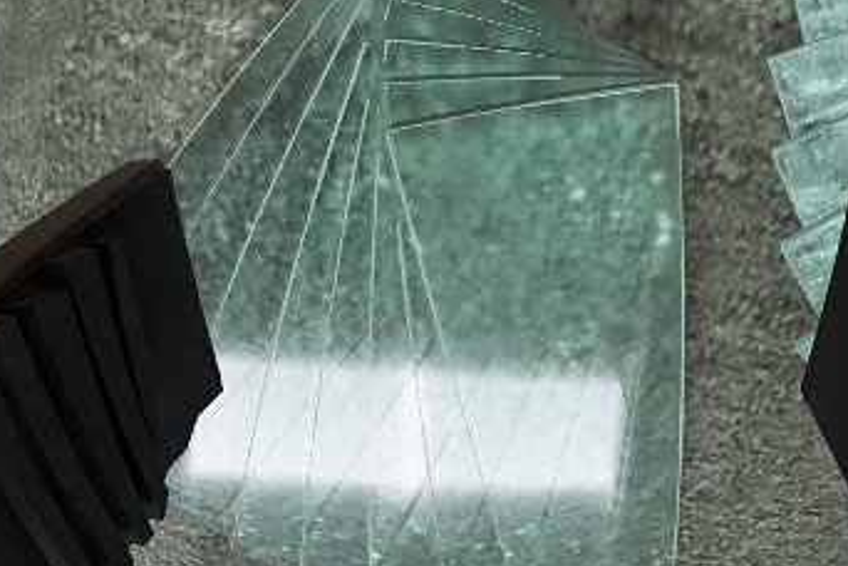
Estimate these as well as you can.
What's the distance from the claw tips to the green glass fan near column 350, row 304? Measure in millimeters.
About 52mm from the green glass fan near column 350, row 304.

